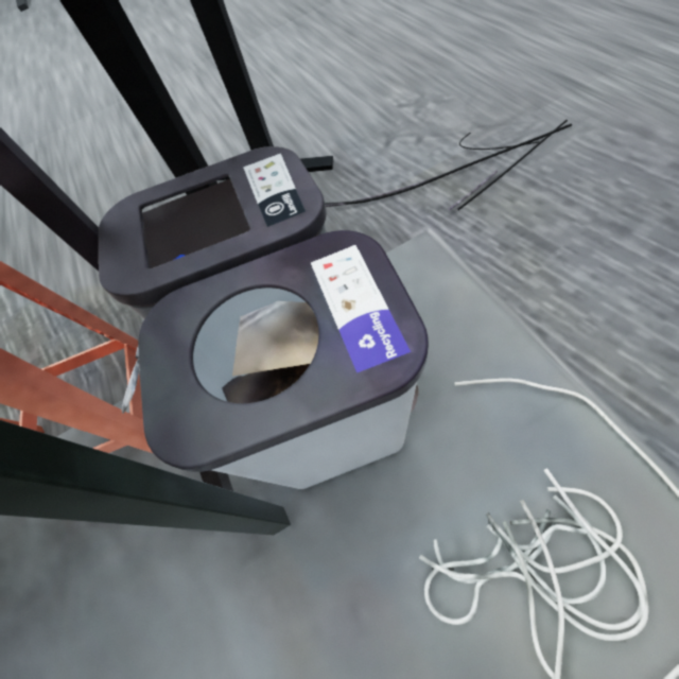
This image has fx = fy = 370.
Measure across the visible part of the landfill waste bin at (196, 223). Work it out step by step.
Actual size ≈ 41.0 cm
Edges: (98, 274), (310, 175)
Size in pixels = √((310 - 98)² + (274 - 175)²) = 234 px
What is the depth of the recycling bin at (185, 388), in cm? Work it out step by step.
Actual size ≈ 39.8 cm
Edges: (143, 425), (422, 320)
Size in pixels = √((422 - 143)² + (425 - 320)²) = 298 px
Distance = focal length · actual size / size in pixels = 370 · 39.8 / 298 = 49.4 cm
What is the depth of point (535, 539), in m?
0.81
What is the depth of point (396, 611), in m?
0.80
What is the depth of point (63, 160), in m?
1.92
